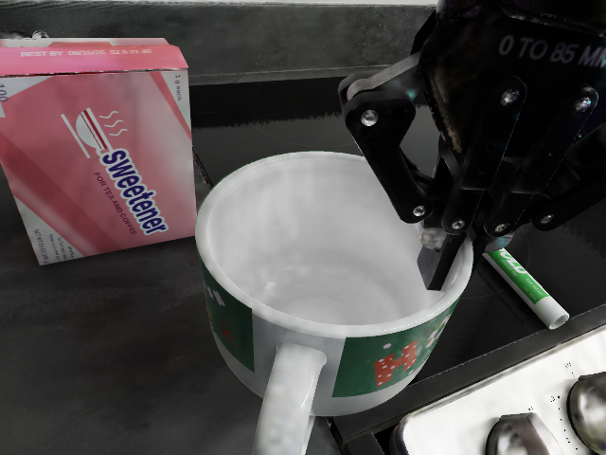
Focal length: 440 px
Verify: the green white marker at x=505, y=260 has smaller depth from the camera than the point at x=196, y=27.
Yes.

Verify: the point at x=24, y=251 has smaller depth from the camera than the point at x=395, y=326.
No.

Verify: the point at x=60, y=274 has smaller depth from the camera than the point at x=224, y=396.
No.

Verify: the point at x=105, y=179 has smaller depth from the camera than the point at x=299, y=238.
No.

